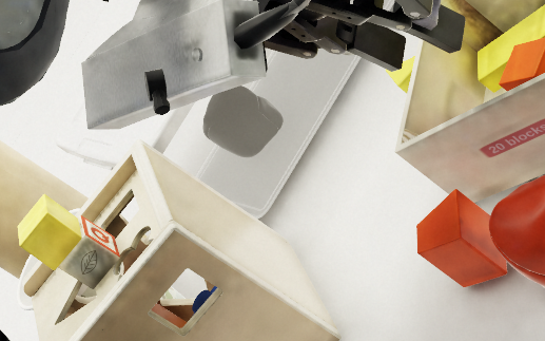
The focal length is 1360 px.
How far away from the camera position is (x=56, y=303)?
0.92 metres

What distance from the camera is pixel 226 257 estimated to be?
33.02 inches

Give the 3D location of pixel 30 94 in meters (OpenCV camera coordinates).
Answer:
(-0.305, -0.097, 1.698)

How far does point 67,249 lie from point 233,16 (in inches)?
11.50

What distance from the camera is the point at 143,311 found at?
0.83 meters

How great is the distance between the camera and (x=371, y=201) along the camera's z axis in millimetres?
941

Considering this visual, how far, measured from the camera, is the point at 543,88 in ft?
2.49

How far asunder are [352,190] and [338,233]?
0.04 m

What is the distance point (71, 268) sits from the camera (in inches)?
34.32

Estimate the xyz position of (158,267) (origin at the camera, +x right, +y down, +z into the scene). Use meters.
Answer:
(-0.069, 0.059, 0.822)

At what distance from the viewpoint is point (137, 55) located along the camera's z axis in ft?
2.23

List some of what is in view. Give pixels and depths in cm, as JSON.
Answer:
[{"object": "letter block", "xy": [89, 265], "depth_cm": 87.4}, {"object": "yellow cube", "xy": [56, 232], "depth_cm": 85.7}]

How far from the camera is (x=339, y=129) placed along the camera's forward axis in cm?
103.1

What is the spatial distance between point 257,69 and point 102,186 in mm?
335
